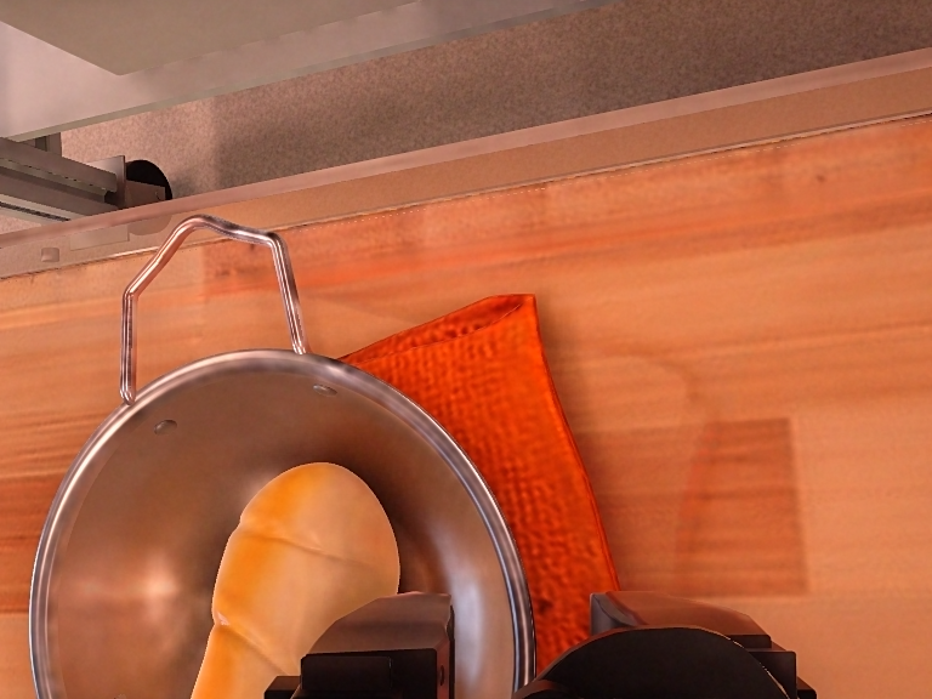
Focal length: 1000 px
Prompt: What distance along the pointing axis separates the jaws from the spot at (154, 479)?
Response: About 1.2 inches

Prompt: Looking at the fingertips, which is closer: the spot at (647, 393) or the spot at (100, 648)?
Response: The spot at (647, 393)

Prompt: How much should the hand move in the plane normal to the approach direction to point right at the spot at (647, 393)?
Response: 1.0 inches right, 1.7 inches up

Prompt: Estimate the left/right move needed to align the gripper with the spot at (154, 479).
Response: 2.7 inches left

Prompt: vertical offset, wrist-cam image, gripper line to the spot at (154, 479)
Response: 1.1 inches up

